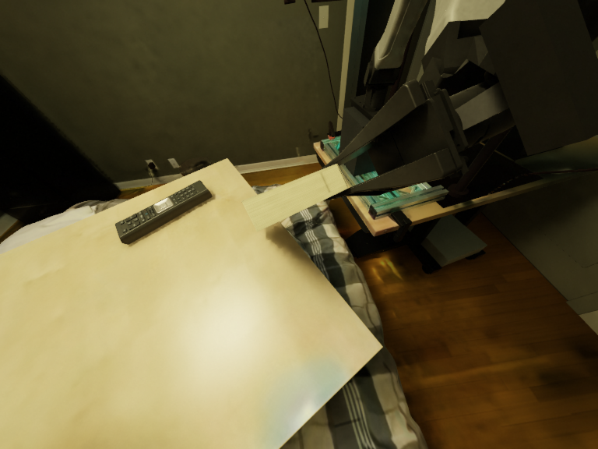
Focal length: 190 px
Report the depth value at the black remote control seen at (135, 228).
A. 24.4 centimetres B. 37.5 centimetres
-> B
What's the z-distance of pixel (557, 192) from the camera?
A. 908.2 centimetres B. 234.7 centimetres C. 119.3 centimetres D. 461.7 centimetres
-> C
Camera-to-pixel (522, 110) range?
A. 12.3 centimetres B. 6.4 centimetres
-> A
